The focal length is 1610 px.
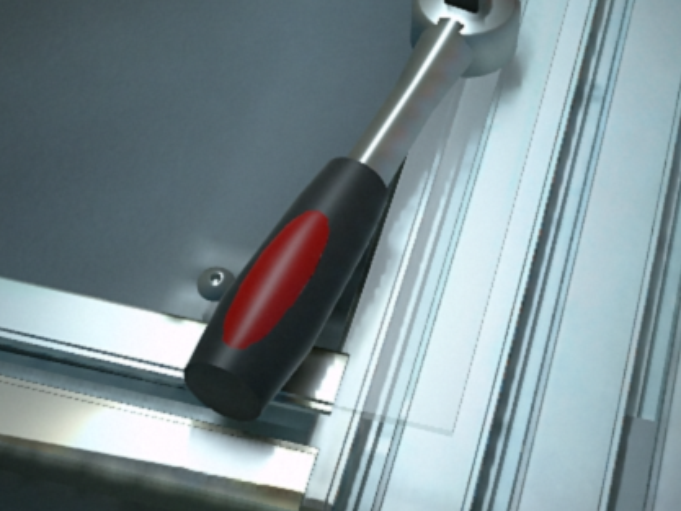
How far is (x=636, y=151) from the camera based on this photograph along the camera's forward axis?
431 millimetres

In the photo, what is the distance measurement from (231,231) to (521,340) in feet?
0.264

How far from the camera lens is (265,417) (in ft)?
1.264

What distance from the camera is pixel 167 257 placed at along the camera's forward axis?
16.28 inches

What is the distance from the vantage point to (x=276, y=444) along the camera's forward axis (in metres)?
0.370

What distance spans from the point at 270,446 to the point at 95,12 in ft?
0.530

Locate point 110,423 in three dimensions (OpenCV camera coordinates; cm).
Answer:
(-5.3, 3.9, 37.3)

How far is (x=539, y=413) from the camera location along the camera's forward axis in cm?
37.9

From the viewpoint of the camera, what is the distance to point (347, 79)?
1.486 ft

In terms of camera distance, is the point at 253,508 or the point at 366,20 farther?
the point at 366,20

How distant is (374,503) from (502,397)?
0.157ft

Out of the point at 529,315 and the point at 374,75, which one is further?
the point at 374,75

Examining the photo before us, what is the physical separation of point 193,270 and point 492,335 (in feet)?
0.257

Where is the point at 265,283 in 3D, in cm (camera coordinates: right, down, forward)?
(-1.7, 0.6, 36.7)

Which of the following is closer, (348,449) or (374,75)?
(348,449)

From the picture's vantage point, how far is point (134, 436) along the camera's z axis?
371mm

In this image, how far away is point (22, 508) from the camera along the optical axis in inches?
14.76
